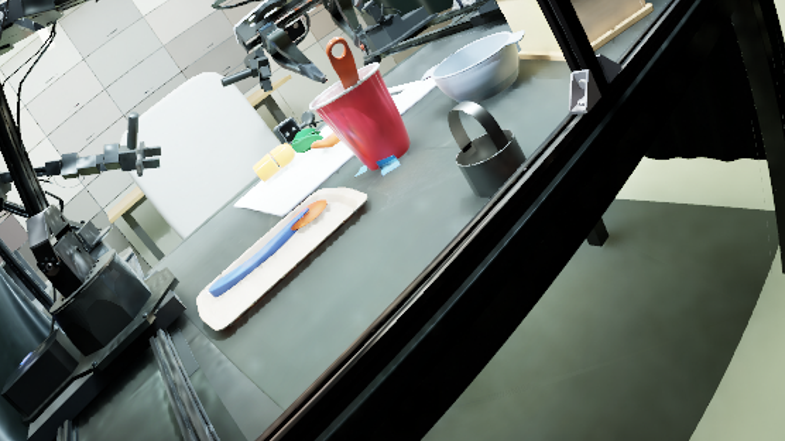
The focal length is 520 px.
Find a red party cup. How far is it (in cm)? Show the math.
Position in the image: (369, 133)
Edge pixels: (339, 137), (395, 104)
Size in pixels = √((395 - 339)² + (137 - 104)²) = 65 px
Physical size ≈ 7.9 cm
Depth = focal length · physical size / size in pixels = 520 · 7.9 / 65 = 63.2 cm
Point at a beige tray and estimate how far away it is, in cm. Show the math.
Position in the image: (284, 260)
Edge pixels: (203, 320), (350, 189)
Size in pixels = √((350 - 203)² + (320 - 189)²) = 197 px
Physical size ≈ 22.6 cm
Depth = focal length · physical size / size in pixels = 520 · 22.6 / 197 = 59.7 cm
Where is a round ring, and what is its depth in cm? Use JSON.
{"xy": [477, 167], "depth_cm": 41.6}
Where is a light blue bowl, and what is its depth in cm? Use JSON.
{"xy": [500, 64], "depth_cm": 59.7}
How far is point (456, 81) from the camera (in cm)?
61.3
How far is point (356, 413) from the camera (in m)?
0.31
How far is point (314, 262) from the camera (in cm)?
52.5
